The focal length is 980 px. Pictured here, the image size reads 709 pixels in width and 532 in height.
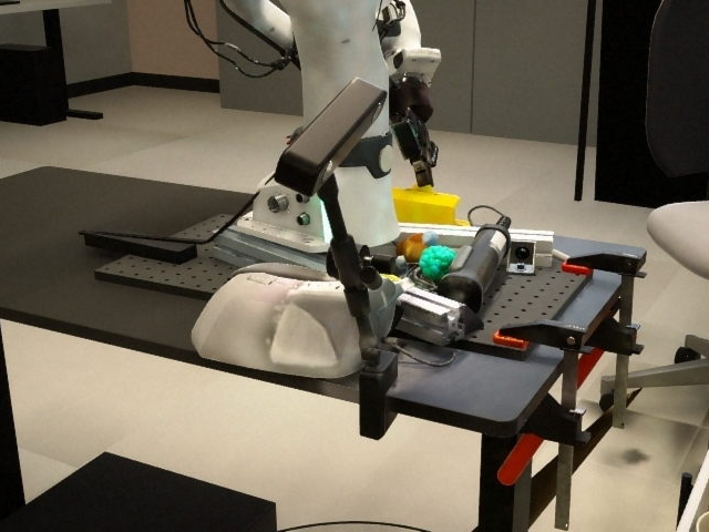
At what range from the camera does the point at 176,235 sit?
1.481m

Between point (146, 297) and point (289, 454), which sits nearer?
point (146, 297)

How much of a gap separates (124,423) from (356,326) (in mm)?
1578

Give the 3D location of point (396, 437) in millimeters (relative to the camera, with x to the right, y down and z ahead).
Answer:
(101, 415, 2368)

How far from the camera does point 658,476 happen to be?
219.6 cm

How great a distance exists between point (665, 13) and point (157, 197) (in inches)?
51.26

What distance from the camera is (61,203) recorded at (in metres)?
1.706

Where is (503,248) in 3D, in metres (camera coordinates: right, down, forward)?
(0.194, -0.022, 1.276)

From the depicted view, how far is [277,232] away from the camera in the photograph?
128.9 centimetres

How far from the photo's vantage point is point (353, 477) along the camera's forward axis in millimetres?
2200

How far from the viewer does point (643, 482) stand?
2.171 metres

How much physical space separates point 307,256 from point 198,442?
1214 millimetres

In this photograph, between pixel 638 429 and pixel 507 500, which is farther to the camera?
pixel 638 429

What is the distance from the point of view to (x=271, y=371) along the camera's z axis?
1066 millimetres

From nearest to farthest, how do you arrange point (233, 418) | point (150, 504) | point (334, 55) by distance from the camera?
point (334, 55)
point (150, 504)
point (233, 418)

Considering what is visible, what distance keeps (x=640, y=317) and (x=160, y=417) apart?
152.8cm

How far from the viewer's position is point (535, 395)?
1.002 metres

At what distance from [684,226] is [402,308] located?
52.60 inches

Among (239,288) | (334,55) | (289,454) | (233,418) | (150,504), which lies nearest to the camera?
(239,288)

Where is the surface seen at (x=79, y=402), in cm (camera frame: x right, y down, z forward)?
(-71.8, 35.7, 254.8)

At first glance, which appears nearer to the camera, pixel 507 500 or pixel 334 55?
pixel 334 55

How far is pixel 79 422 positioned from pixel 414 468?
0.857m

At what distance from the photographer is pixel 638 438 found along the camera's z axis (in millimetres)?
2355
